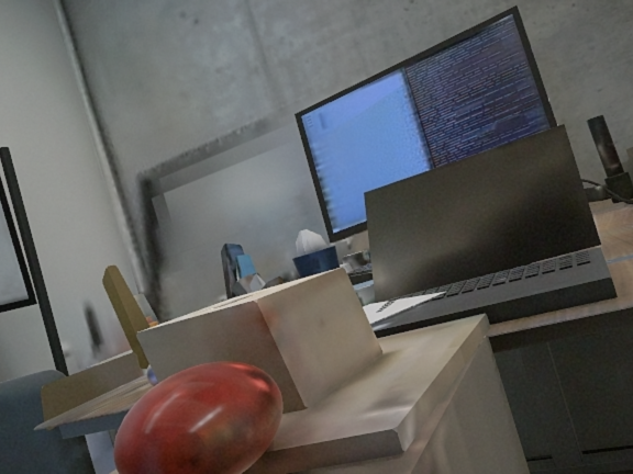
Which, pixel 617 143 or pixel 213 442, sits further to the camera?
pixel 617 143

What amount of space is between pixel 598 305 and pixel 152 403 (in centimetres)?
32.6

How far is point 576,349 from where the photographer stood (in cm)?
179.0

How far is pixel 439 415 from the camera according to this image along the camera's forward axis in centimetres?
30.1

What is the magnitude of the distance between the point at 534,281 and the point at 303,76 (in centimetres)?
172.5

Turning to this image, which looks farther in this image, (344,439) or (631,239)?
(631,239)

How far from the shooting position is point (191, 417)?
24.7 centimetres

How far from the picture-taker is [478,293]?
545mm

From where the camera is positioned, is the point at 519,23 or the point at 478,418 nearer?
the point at 478,418

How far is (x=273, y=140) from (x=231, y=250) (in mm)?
543

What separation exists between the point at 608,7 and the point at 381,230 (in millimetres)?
1351

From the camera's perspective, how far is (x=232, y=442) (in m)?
0.248

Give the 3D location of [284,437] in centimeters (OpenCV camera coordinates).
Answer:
(-1.6, 10.3, 30.3)

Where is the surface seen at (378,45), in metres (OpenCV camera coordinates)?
(0.209, -0.644, 1.977)

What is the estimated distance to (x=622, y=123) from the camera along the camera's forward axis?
5.507ft

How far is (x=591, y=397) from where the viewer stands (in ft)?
5.850

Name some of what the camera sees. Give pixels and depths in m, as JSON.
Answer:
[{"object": "shiny red ellipsoid", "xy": [234, 418], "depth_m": 0.254}, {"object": "paper", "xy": [404, 303], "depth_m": 0.615}, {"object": "tissue", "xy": [317, 241], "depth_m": 0.947}, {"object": "laptop", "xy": [474, 224], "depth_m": 0.699}]

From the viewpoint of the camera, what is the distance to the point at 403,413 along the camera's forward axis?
11.07 inches
